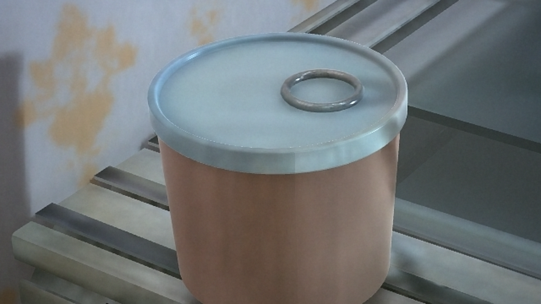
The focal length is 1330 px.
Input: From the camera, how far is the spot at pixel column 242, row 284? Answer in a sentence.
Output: It's roughly 37.4 centimetres from the lens.
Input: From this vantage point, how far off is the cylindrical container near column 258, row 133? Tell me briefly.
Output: Estimated at 35.9 centimetres.
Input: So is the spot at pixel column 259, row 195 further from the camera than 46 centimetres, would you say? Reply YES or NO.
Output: NO
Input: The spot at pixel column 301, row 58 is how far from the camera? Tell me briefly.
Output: 39.8 centimetres from the camera.
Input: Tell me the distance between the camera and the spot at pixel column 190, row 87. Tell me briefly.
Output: 38.4 centimetres from the camera.
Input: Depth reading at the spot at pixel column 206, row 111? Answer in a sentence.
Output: That's 37.1 centimetres.
